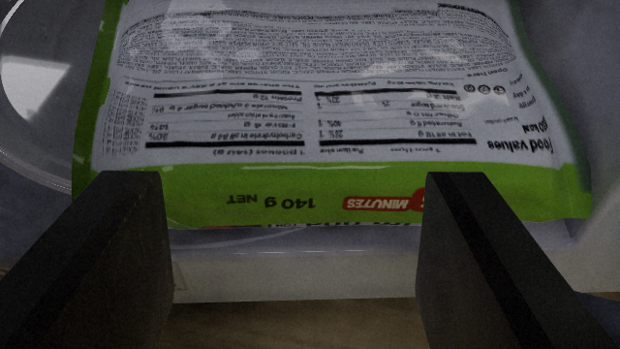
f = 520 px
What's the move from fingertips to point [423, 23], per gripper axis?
right 4.3 cm, then up 1.4 cm, then forward 12.5 cm
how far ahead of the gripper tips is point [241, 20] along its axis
12.3 cm
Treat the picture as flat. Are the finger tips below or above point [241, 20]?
below
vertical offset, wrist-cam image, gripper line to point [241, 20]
up 1.6 cm
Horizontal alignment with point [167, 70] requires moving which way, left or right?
left
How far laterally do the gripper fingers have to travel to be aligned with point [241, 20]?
left 2.2 cm
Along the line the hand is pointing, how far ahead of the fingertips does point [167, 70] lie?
10.0 cm
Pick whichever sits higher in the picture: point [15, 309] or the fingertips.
the fingertips
